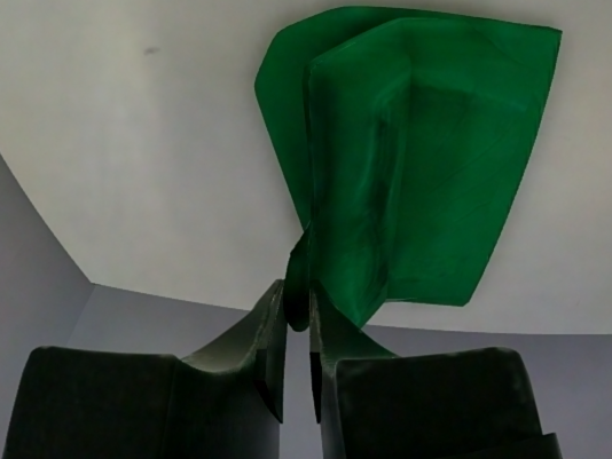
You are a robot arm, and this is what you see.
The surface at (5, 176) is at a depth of twenty-three centimetres.
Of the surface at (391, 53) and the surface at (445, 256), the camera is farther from the surface at (445, 256).
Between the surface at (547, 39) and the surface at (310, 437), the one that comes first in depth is the surface at (547, 39).
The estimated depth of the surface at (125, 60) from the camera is fourteen centimetres.
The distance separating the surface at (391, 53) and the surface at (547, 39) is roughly six centimetres.
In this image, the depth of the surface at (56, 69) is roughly fifteen centimetres.
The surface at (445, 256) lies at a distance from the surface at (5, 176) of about thirty-three centimetres.
